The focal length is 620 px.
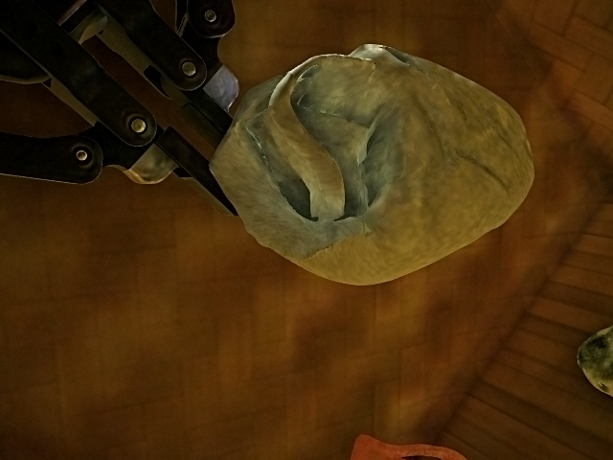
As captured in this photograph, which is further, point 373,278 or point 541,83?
point 541,83

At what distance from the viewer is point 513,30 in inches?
12.54

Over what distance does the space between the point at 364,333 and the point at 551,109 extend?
16.2cm

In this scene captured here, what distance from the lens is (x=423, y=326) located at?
33.1cm

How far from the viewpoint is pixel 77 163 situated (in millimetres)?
187

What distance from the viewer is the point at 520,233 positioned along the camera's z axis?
352mm

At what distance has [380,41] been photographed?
0.289 metres

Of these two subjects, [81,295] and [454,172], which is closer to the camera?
[454,172]

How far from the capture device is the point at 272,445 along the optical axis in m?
0.300

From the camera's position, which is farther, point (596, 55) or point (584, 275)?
point (584, 275)

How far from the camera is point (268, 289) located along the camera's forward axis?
284 mm

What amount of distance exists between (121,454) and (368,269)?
0.149 metres

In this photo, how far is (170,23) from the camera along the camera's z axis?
24.3 cm

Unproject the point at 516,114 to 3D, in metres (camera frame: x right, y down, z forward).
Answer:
(0.069, -0.038, 0.204)

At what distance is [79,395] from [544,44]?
0.899ft

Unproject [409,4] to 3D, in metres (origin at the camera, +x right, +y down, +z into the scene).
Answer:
(0.048, -0.106, 0.293)

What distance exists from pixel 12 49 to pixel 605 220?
1.043ft
